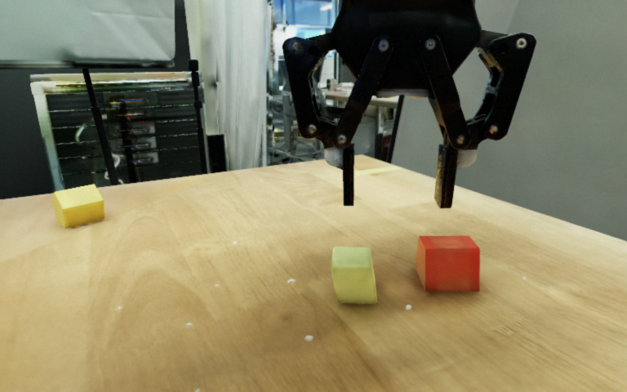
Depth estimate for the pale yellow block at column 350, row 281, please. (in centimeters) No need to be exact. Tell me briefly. I'd estimate 28 centimeters.
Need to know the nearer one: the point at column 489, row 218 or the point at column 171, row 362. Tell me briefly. That would be the point at column 171, row 362.
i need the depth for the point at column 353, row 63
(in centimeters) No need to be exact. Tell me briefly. Somewhere near 24 centimeters.
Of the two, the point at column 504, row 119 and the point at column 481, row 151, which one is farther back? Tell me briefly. It would be the point at column 481, row 151.
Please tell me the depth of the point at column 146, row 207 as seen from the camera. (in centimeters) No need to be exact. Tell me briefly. 50 centimeters.
